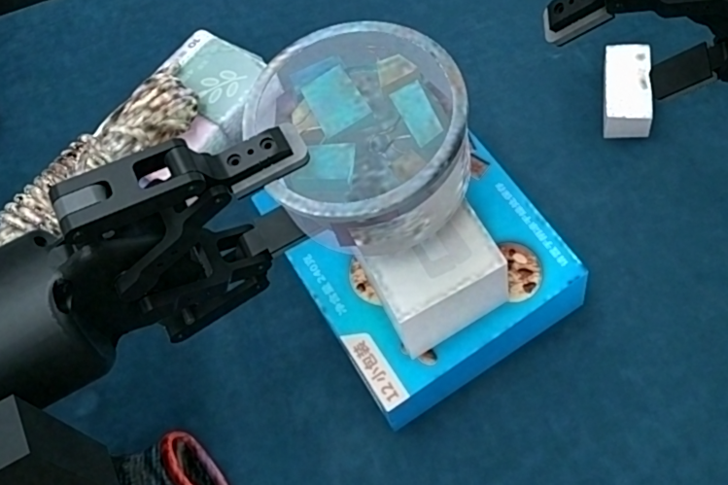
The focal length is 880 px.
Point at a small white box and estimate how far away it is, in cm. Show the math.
Pixel: (632, 75)
Edge pixels: (627, 44), (627, 136)
Apparent size = 136 - 44 = 92 px
Physical size ≈ 6.4 cm
Distance from the camera = focal length × physical size / apparent size = 880 × 6.4 / 92 = 61.2 cm
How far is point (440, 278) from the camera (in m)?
0.452
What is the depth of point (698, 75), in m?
0.481
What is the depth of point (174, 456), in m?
0.502
